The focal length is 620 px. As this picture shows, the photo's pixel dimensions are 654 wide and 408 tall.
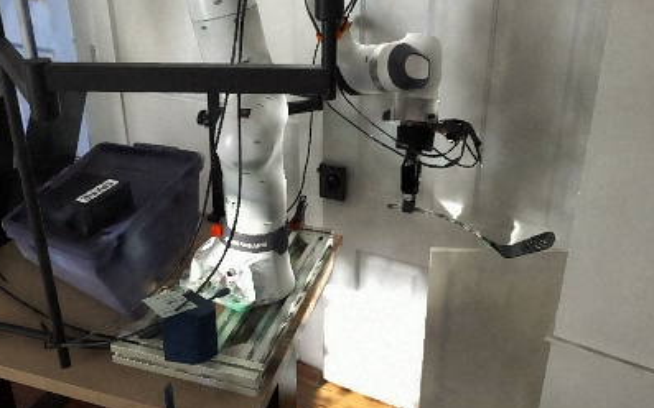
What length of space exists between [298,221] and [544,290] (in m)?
0.551

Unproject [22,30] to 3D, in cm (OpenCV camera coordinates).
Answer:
(-124.7, -71.0, 244.9)

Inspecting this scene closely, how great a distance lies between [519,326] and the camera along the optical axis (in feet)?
4.691

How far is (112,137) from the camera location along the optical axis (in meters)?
2.364

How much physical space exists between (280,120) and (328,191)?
78.8cm

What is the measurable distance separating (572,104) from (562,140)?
0.293 ft

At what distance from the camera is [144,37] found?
209.2 cm

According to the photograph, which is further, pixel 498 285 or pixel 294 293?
pixel 498 285

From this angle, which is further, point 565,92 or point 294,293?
point 565,92

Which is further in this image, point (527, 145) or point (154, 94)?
point (154, 94)

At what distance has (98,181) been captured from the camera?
3.992ft

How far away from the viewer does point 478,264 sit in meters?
1.352

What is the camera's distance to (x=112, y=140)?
2371 mm

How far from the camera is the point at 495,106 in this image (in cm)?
151.4

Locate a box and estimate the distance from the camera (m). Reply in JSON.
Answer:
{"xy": [106, 203], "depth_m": 1.162}

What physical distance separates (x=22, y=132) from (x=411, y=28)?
3.205 feet

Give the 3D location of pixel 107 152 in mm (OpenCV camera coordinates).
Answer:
(-536, -127, 1493)

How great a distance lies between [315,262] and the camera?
129.9 centimetres
